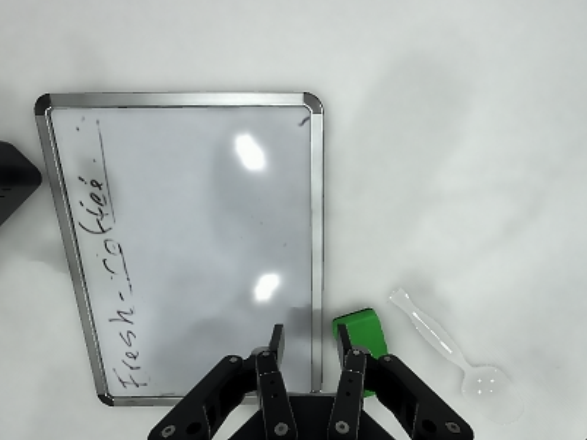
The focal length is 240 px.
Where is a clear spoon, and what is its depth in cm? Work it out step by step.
Location: (489, 402)
Edges: (391, 293), (518, 420)
Apparent span = √((518 - 391)² + (420 - 293)²) = 180 px
Real span ≈ 21.7 cm
Distance from the camera = focal length · real span / apparent span = 240 · 21.7 / 180 = 28.9 cm
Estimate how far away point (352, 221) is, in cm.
27.3
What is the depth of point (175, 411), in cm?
11.1
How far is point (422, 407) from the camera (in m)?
0.113
